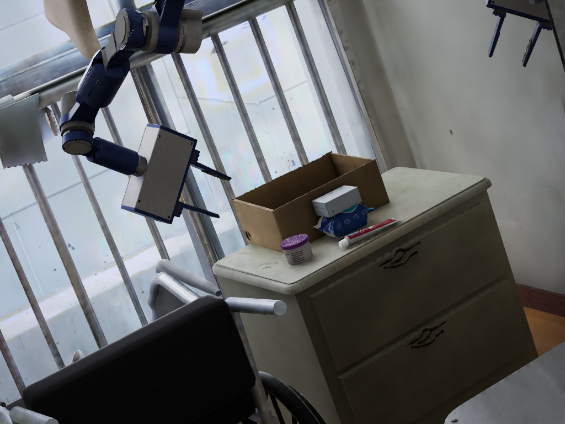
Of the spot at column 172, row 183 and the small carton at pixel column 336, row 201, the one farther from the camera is the small carton at pixel column 336, row 201.
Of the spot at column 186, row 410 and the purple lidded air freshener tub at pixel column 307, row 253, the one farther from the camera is the purple lidded air freshener tub at pixel column 307, row 253.
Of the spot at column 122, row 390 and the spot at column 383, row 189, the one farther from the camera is the spot at column 383, row 189.
